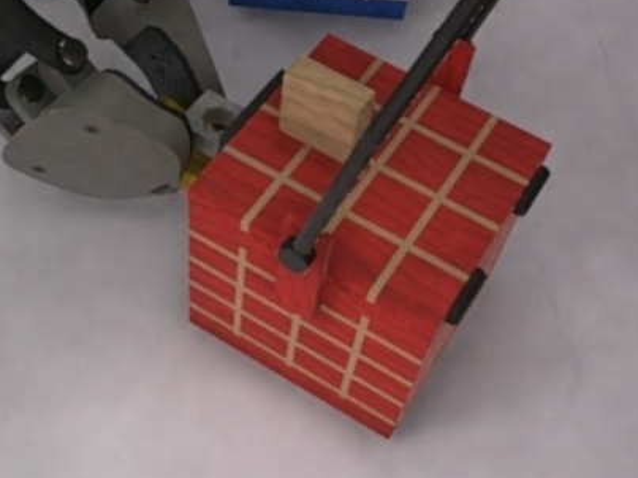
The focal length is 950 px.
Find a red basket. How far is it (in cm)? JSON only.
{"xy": [374, 230], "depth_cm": 23.5}
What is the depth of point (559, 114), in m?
0.352
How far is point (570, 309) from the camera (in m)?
0.306
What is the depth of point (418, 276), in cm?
22.9
